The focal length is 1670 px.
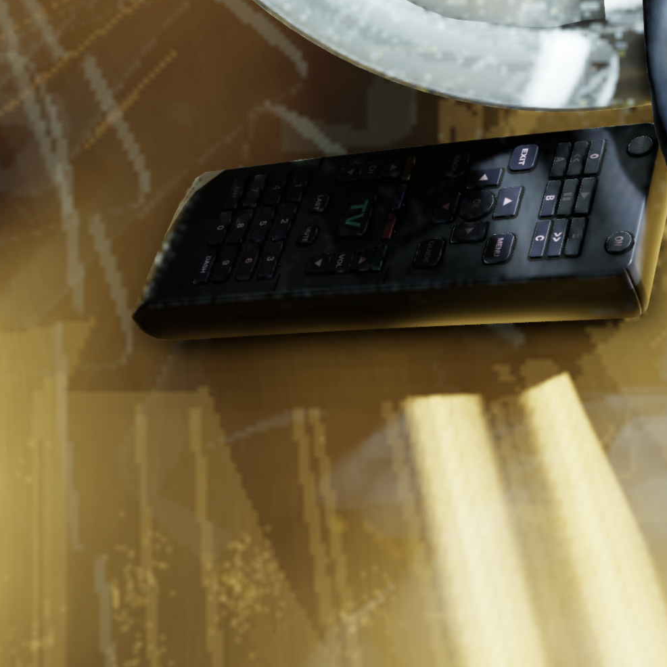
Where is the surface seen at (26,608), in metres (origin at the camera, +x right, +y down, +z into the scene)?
(-0.086, 0.077, 0.465)

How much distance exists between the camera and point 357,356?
474mm

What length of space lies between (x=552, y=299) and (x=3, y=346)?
20.2 centimetres

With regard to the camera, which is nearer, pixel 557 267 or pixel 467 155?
pixel 557 267

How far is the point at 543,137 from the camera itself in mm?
460

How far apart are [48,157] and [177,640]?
237 mm

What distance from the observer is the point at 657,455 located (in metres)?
0.408

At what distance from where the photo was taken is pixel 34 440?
51.0 cm

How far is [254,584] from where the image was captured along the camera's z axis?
1.429 feet

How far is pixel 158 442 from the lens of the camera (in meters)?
0.486

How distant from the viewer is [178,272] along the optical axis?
19.28 inches

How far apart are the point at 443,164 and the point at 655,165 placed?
6.3cm

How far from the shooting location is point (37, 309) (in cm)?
55.3

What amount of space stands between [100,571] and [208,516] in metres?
0.034

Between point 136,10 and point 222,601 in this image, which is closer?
point 222,601

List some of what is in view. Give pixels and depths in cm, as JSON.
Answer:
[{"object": "black remote control", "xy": [281, 250], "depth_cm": 47.5}]

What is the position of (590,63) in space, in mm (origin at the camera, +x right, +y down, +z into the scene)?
(70, -73, 451)

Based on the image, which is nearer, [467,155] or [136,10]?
[467,155]
